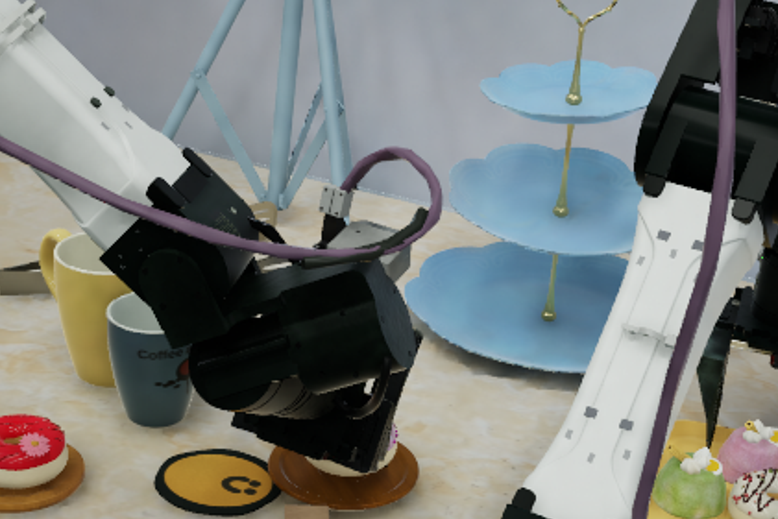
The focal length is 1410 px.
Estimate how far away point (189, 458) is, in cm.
102.5
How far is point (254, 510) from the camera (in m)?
0.98
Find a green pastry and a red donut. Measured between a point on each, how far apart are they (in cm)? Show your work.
Green pastry: pixel (695, 475), depth ~ 101.3 cm
Red donut: pixel (4, 446), depth ~ 95.6 cm
Gap in the image plane ~ 48.0 cm
Depth gap = 101.3 - 95.6 = 5.7 cm
Total distance = sqrt(gap in the image plane**2 + depth gap**2) = sqrt(48.0**2 + 5.7**2) = 48.3 cm
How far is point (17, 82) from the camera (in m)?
0.74
